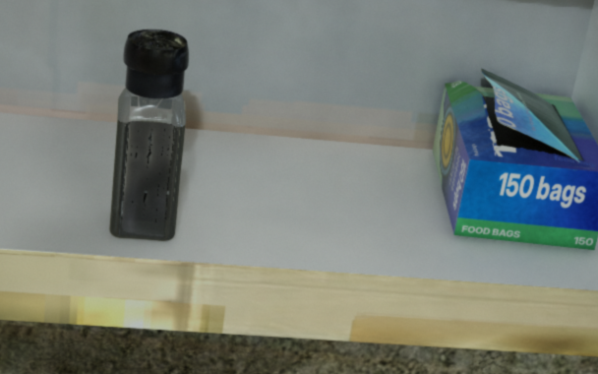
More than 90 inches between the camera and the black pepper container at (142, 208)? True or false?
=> false
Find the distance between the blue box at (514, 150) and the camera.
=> 44.2 inches
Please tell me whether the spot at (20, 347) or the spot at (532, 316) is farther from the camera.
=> the spot at (20, 347)
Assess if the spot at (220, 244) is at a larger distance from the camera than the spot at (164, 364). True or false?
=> false
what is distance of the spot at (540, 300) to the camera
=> 42.5 inches
